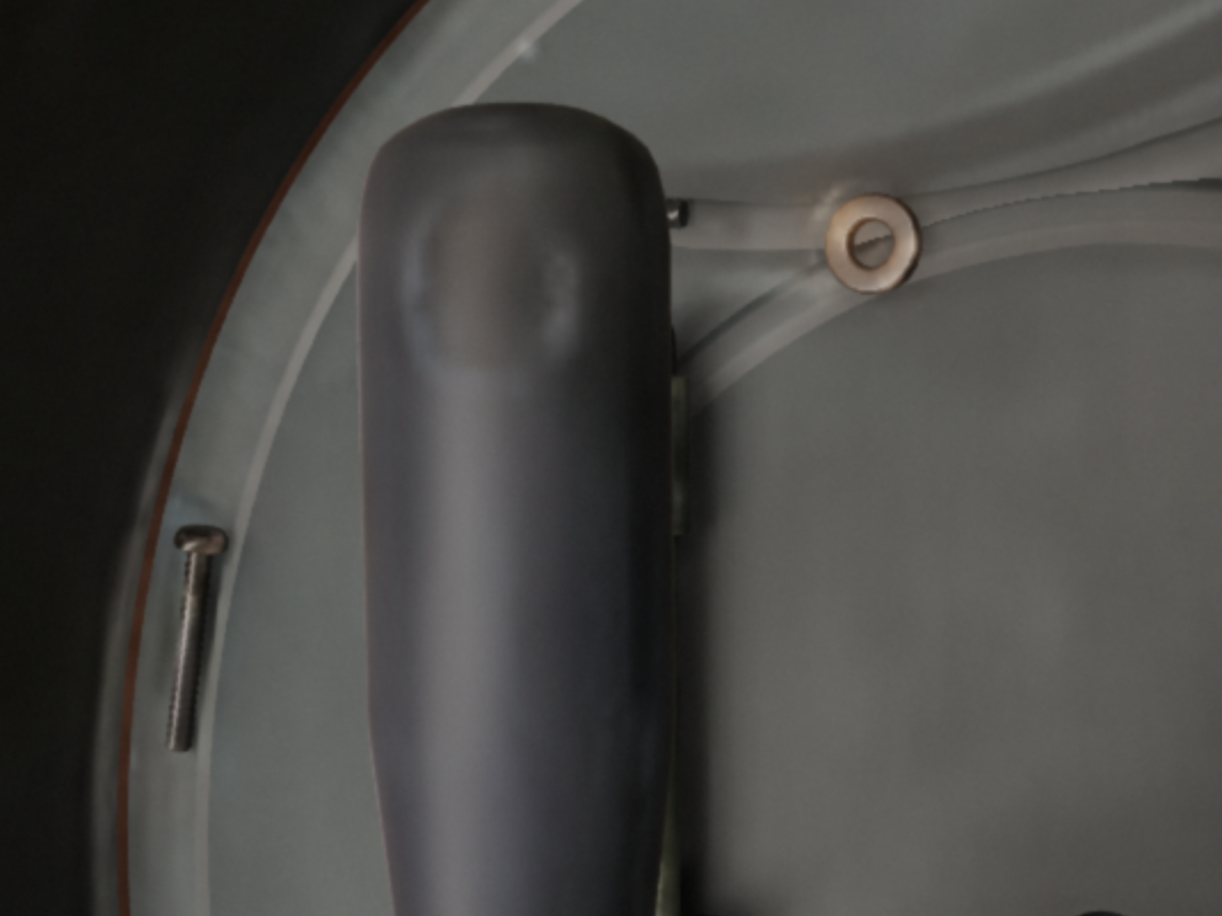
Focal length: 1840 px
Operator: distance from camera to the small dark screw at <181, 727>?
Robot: Roughly 0.276 meters.
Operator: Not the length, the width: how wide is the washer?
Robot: Somewhere near 0.012 meters.
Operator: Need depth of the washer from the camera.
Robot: Approximately 0.219 meters.
